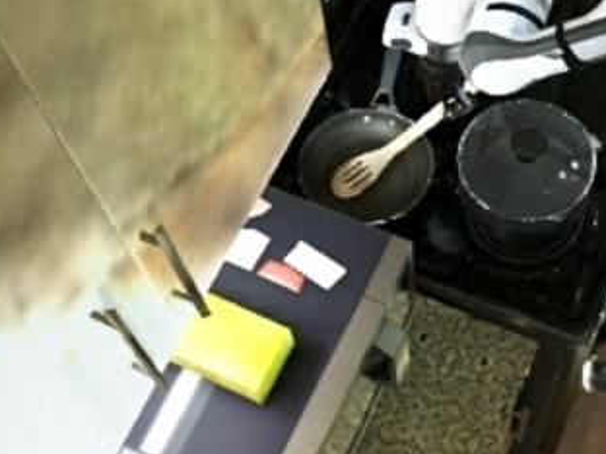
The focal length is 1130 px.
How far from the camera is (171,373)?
148.0 centimetres

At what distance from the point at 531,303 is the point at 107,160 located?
3.185 feet

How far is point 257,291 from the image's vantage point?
1.52 m

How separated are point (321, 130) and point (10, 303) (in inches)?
41.08

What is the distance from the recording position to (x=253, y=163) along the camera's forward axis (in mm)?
1188

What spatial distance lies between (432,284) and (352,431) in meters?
0.29

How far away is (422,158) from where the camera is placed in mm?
1803

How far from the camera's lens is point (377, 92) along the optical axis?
1834 millimetres

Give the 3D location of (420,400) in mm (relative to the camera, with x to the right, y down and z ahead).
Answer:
(180, 266, 1720)

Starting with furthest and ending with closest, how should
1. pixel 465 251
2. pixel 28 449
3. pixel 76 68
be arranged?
pixel 465 251
pixel 28 449
pixel 76 68

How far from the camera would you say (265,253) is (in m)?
1.54

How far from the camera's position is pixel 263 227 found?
155.7cm

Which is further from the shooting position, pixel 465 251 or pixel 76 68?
pixel 465 251

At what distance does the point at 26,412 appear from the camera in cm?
92.3

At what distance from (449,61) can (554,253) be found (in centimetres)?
35.0

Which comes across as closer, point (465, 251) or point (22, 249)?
point (22, 249)

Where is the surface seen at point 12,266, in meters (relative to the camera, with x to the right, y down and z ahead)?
(-0.208, 0.029, 0.823)

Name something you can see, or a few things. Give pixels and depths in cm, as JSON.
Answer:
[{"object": "pot lid", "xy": [511, 165], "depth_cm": 167.0}, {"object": "wooden spoon", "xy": [383, 156], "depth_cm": 180.1}]
